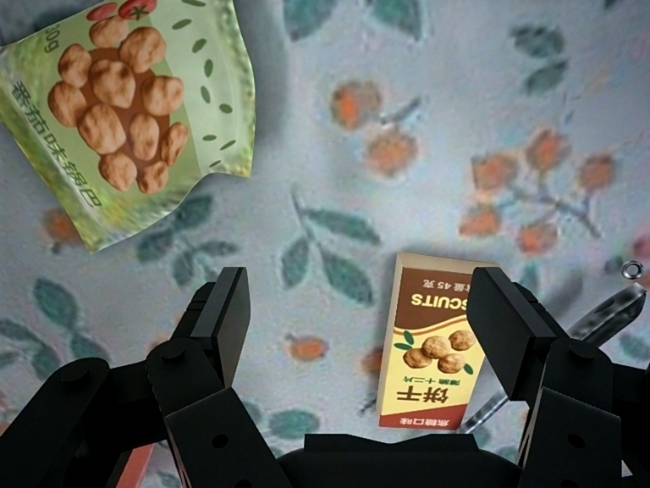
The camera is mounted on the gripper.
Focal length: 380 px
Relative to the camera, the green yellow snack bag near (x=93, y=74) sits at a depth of 14.2cm.
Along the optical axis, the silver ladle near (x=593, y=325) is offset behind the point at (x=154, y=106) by 5.0cm.
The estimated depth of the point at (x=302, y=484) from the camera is 6.1cm.
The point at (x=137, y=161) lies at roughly 15.3cm from the camera.
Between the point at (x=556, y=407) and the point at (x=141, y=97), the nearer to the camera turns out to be the point at (x=556, y=407).
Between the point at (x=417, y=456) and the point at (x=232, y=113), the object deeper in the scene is the point at (x=232, y=113).
